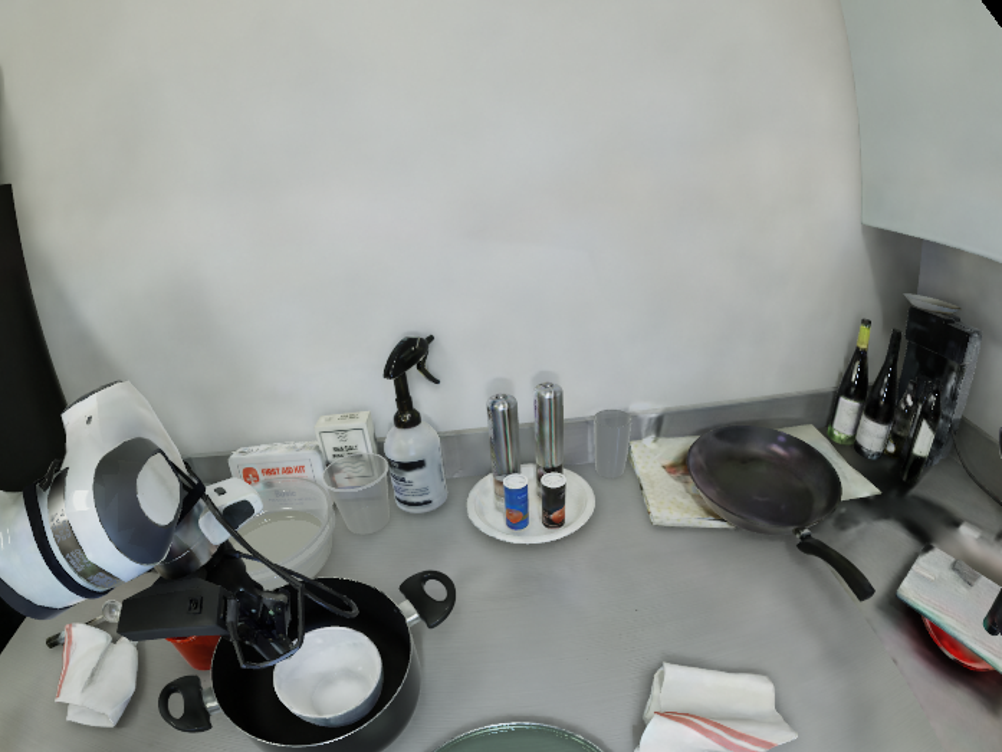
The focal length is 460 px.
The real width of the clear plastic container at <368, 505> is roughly 0.10 m.
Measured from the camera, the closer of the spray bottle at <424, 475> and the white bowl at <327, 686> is the white bowl.
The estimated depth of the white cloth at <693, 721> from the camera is 0.35 m.
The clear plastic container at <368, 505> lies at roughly 0.76 m from the camera.
